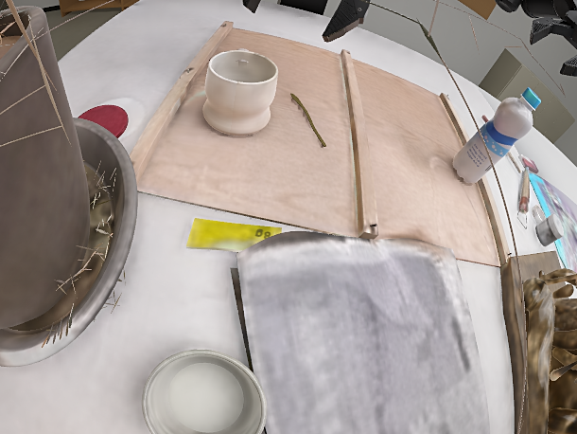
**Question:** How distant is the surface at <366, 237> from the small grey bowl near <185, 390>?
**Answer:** around 23.7 cm

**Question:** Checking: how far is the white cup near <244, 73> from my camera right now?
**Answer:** around 33.2 cm

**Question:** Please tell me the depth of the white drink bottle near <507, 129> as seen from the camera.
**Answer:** around 30.7 cm

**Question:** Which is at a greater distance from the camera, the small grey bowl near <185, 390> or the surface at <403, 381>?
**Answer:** the surface at <403, 381>

